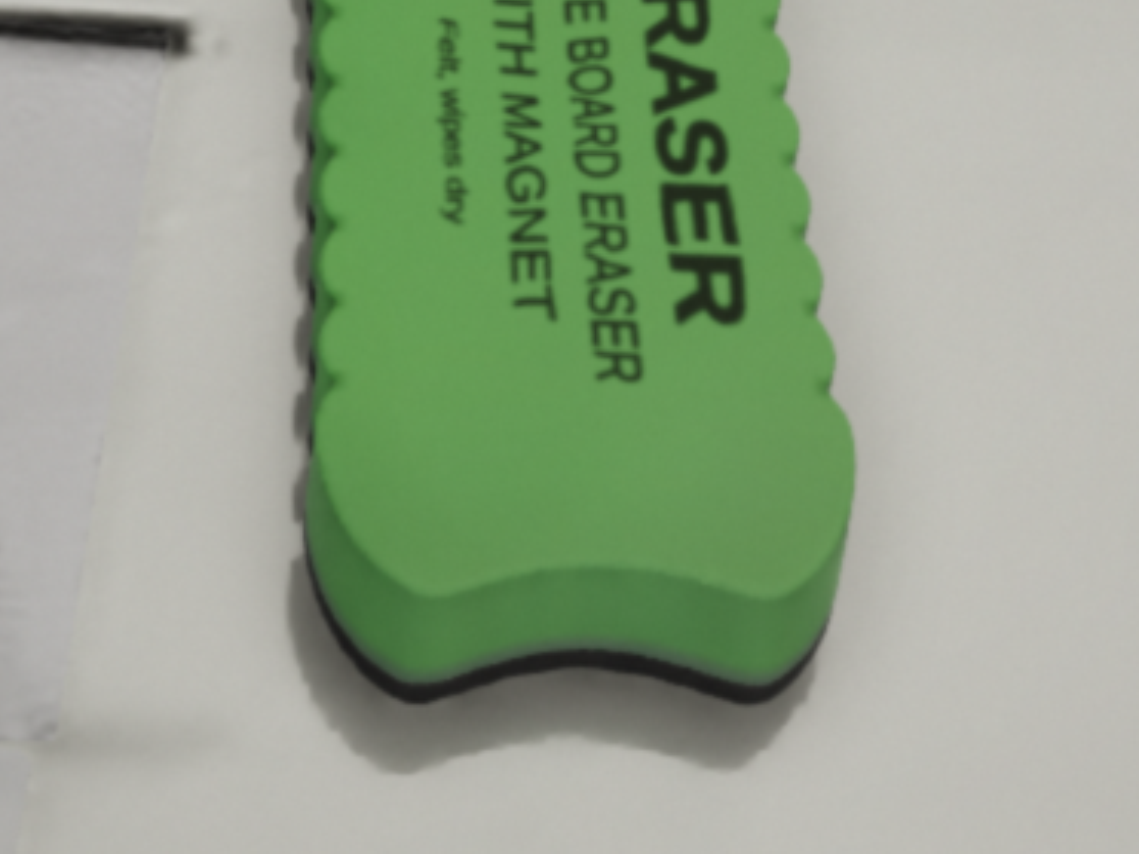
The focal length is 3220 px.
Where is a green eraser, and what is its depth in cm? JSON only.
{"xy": [598, 463], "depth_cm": 31.2}
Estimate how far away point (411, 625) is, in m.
0.301
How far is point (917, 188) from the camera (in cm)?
36.6
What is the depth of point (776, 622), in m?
0.304
